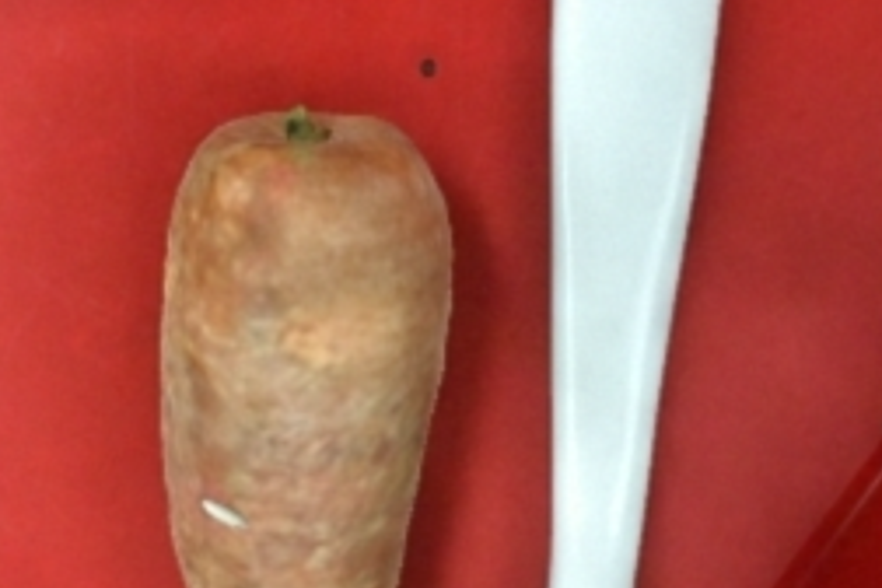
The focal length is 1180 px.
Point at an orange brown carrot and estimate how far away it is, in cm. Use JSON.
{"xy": [302, 526], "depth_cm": 13.3}
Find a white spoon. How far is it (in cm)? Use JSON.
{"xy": [635, 176], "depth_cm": 14.3}
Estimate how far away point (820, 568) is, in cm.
17.5
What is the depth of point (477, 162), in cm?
15.0
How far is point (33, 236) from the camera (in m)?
0.150
